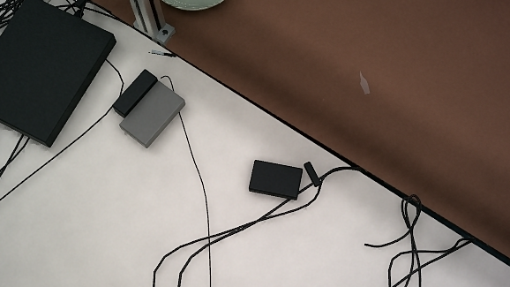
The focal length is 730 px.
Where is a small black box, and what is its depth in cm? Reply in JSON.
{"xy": [131, 93], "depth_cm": 141.5}
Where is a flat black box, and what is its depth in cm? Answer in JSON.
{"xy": [39, 59], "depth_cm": 144.2}
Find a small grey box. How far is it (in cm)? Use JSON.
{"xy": [154, 118], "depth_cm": 140.7}
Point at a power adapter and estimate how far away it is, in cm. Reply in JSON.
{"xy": [278, 181], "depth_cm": 136.2}
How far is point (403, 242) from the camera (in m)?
1.337
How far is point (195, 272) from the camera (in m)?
1.338
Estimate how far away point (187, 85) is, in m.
1.450
